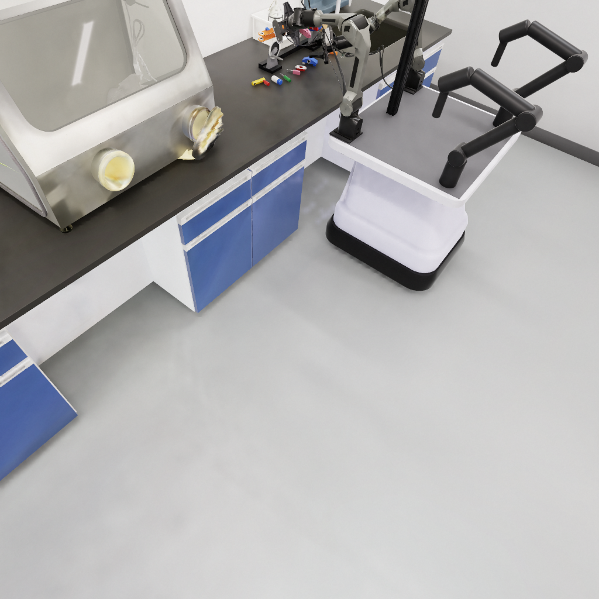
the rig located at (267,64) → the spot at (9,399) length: 6.0 ft
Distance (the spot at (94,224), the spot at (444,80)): 4.2 ft
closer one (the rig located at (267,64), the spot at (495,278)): the rig located at (267,64)
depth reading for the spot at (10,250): 4.3 ft
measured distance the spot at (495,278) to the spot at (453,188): 3.1 ft
